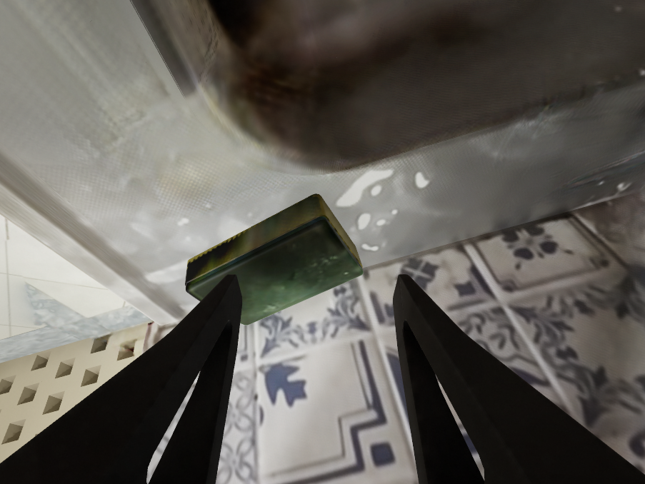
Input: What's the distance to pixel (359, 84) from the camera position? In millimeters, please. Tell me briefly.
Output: In this image, the depth of pixel (359, 84) is roughly 232 millimeters.
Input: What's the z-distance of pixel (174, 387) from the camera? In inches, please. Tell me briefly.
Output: In this image, the depth of pixel (174, 387) is roughly 2.5 inches.
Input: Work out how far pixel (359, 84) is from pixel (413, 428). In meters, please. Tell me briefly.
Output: Taking depth into account, pixel (359, 84) and pixel (413, 428) are 0.218 meters apart.
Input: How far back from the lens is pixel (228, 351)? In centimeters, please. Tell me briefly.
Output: From where the picture was taken, pixel (228, 351) is about 9.7 centimeters away.
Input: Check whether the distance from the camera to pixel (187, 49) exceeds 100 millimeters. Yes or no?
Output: yes
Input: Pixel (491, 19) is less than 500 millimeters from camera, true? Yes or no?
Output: yes
